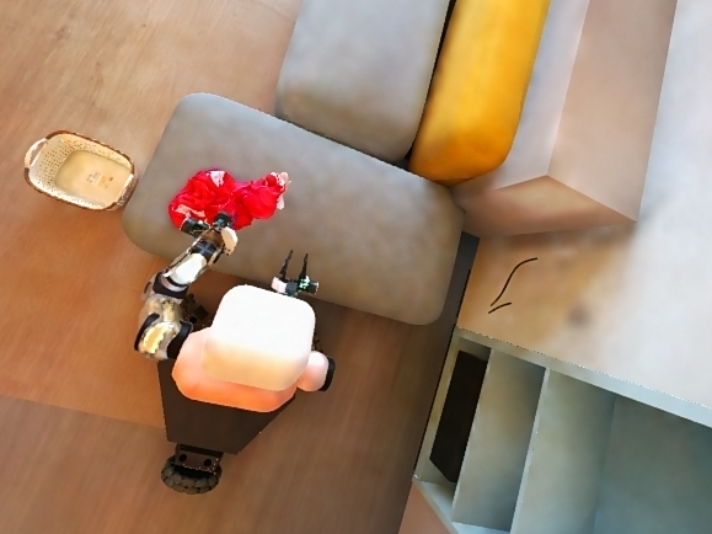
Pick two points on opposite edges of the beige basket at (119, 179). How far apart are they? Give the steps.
Actual size ≈ 24.5 cm
Edge pixels: (66, 204), (92, 139)
Size in pixels = √((92 - 66)² + (204 - 139)²) = 70 px
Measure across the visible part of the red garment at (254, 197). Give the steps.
Actual size ≈ 10.9 cm
Edge pixels: (249, 183), (263, 218)
Size in pixels = √((263 - 249)² + (218 - 183)²) = 38 px
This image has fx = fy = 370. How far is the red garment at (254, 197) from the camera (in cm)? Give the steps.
Depth = focal length · actual size / size in pixels = 370 · 10.9 / 38 = 106.1 cm
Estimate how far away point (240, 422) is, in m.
1.385
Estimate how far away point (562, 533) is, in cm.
120.9
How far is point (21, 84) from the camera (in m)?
1.399
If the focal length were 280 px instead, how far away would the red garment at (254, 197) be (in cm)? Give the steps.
Depth = focal length · actual size / size in pixels = 280 · 10.9 / 38 = 80.3 cm
